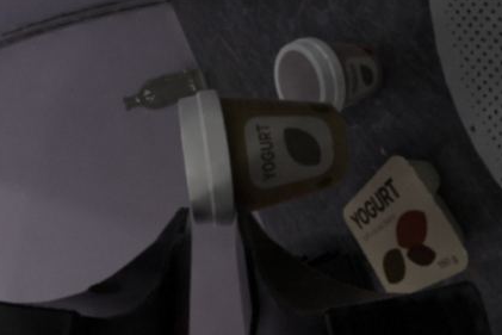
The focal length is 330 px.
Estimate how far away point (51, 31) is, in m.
0.63
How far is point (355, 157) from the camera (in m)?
0.31
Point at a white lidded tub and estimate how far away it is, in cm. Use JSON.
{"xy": [357, 66], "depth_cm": 22.4}
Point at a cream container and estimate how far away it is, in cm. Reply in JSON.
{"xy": [407, 208], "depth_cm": 21.0}
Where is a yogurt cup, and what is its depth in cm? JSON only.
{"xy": [291, 147], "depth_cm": 13.9}
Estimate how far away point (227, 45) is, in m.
0.50
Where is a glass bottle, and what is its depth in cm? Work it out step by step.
Location: (156, 90)
Edge pixels: (124, 103), (205, 79)
Apparent span = sqrt((205 - 124)^2 + (103 - 79)^2) = 84 px
True span ≈ 16.2 cm
Distance from the camera = focal length * true span / apparent span = 330 * 16.2 / 84 = 63.6 cm
